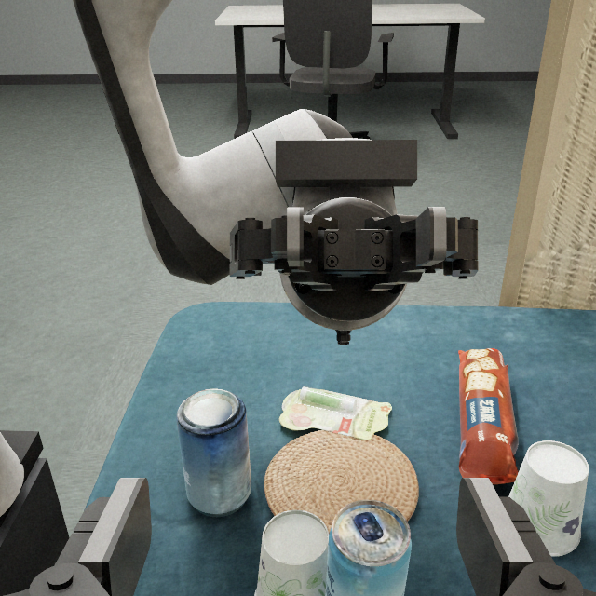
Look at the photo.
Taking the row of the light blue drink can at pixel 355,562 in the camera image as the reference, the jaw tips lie above it.
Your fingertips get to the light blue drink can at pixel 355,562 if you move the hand 36 millimeters to the right, 177 millimeters down and 196 millimeters forward.
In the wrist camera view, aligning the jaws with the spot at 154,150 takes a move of 106 millimeters to the left and 81 millimeters up.
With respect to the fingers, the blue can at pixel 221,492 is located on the left.
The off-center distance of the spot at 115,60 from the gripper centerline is 124 millimeters to the left.
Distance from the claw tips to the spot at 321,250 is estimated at 167 millimeters.
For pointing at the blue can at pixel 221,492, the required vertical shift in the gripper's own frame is down.
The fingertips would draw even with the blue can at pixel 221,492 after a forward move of 370 millimeters.
